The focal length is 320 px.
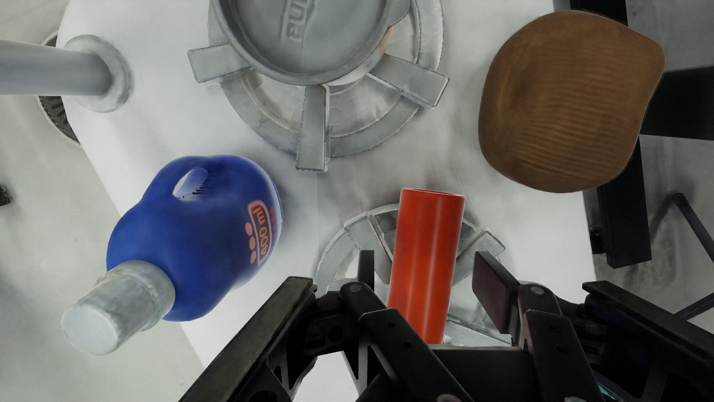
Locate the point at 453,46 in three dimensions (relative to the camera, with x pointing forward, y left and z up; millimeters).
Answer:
(183, -55, 88)

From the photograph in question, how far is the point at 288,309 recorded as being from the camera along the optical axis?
96 millimetres

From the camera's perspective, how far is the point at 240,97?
18.7cm

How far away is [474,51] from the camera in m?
0.183

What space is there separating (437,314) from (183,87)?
201 mm

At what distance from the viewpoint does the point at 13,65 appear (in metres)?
0.144

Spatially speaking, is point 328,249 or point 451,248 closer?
point 451,248

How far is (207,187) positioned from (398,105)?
4.40 inches

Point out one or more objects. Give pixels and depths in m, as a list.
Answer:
- brown rounded block [542, 112]: 0.126 m
- blue bottle [244, 210]: 0.156 m

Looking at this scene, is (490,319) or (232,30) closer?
(232,30)

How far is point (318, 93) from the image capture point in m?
0.171

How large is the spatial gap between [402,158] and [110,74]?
186 millimetres

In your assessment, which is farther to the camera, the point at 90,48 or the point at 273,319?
the point at 90,48

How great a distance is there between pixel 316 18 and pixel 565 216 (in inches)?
7.48

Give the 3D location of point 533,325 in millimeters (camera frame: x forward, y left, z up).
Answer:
(89, -49, -35)

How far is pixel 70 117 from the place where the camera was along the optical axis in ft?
0.685

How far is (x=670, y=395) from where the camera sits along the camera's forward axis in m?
0.090

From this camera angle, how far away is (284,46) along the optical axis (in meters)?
0.125
